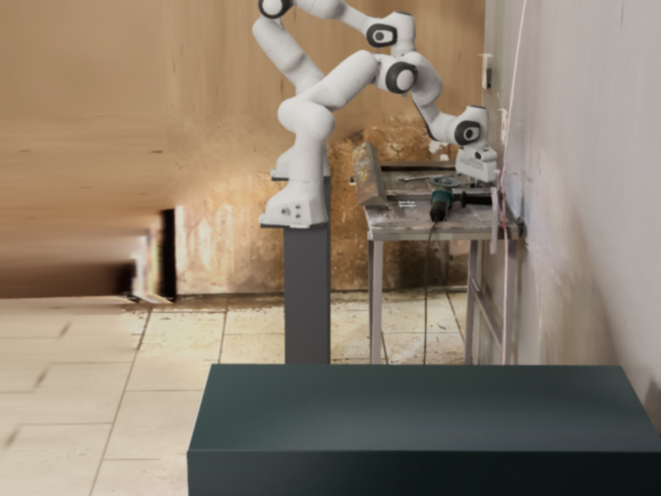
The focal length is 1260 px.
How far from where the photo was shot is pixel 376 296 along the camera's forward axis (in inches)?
160.37

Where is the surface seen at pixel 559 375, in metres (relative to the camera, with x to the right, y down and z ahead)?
(0.461, 0.256, 2.545)

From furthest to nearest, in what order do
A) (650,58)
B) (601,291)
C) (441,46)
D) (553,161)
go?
1. (441,46)
2. (553,161)
3. (601,291)
4. (650,58)

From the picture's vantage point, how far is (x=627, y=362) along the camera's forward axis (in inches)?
110.45

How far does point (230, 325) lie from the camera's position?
5629 mm

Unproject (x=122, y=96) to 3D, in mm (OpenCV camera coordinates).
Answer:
(-946, -688, 5742)

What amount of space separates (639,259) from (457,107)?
10.730 ft

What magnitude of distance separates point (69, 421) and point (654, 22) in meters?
2.865

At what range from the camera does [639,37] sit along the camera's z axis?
2677mm

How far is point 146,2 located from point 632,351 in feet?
11.446

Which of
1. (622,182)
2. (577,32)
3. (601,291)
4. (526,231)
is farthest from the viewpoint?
(526,231)

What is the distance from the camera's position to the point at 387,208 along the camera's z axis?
421.8 centimetres

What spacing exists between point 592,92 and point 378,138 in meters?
2.833

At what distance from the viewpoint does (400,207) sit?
4.222 meters

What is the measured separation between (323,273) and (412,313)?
1.766 meters

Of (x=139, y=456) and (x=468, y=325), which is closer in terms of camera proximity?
(x=139, y=456)

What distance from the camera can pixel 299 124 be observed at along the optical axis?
3.907 meters

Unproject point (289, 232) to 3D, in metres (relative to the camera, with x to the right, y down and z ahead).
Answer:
(-0.130, -0.051, 4.023)

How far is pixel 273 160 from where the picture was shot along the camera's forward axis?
5.889 metres

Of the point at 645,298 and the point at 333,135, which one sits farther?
the point at 333,135

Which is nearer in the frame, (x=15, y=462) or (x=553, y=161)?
(x=553, y=161)

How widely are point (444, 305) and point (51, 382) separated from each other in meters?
1.879

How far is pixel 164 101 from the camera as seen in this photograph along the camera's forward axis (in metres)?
5.764
